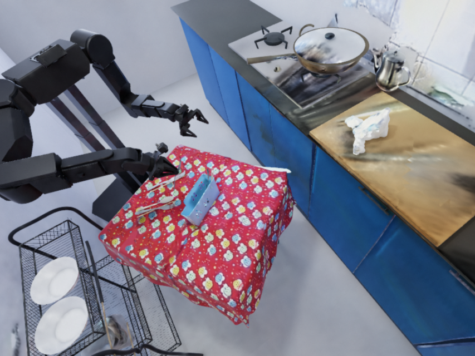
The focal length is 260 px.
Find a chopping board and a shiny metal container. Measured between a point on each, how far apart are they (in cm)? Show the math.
Chopping board: at (419, 154), depth ≈ 94.0 cm
Shiny metal container: at (393, 63), depth ≈ 107.5 cm
Gap across the image ≈ 39.3 cm
Depth gap = 107.5 − 94.0 = 13.5 cm
Distance = √(gap across the image² + depth gap²) = √(39.3² + 13.5²) = 41.6 cm
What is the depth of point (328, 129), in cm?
105.9
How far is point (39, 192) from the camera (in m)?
0.819
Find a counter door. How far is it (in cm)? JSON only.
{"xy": [239, 126], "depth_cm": 211.5}
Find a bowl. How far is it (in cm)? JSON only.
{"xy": [50, 338], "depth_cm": 80.6}
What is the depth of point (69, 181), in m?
0.833
